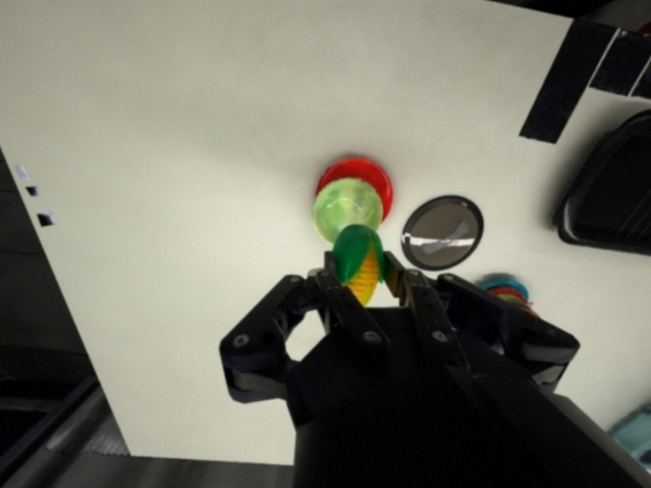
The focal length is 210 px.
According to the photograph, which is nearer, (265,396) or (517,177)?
(265,396)

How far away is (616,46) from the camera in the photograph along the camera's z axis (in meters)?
0.213

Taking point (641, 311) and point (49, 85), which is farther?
point (641, 311)

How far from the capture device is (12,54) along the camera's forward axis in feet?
0.697

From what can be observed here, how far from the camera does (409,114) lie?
0.774 ft

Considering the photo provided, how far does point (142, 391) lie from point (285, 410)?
297mm

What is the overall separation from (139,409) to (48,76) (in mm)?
593

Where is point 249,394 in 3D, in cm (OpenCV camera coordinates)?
(-2.9, 5.7, 7.9)

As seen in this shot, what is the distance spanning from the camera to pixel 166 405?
1.457 ft

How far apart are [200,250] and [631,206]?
1.964 feet

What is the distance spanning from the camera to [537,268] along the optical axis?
0.315 m

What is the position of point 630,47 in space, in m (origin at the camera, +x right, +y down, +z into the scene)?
(0.320, -0.206, 0.213)

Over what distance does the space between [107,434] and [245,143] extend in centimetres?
115.1

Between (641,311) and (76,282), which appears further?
(641,311)

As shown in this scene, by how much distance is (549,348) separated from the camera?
0.249ft

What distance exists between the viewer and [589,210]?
0.910ft

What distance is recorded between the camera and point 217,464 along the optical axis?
0.684m

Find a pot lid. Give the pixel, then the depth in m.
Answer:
(448, 231), 0.280 m
